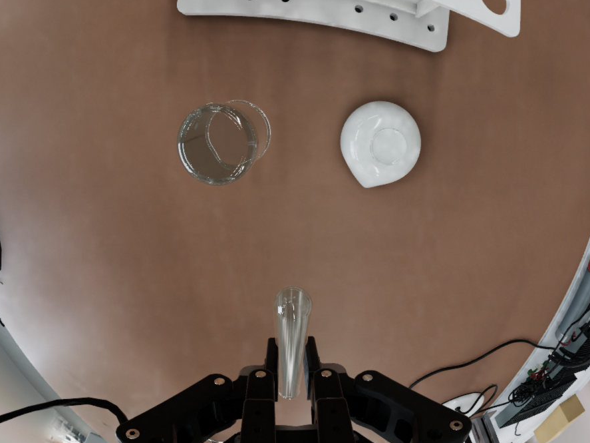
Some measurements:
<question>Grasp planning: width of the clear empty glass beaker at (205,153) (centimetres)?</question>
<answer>About 4.8cm.</answer>
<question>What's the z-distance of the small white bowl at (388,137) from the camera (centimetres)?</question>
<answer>About 19.5cm from the camera.</answer>
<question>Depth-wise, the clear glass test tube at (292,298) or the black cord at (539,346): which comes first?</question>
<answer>It looks like the clear glass test tube is nearer.</answer>
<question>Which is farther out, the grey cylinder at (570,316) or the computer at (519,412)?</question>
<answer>I think the computer.</answer>
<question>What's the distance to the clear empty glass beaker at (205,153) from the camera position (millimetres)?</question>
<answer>The camera is 159mm from the clear empty glass beaker at (205,153).</answer>
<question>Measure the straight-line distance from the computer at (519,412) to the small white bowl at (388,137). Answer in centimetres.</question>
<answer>Best guess: 74.8cm.</answer>
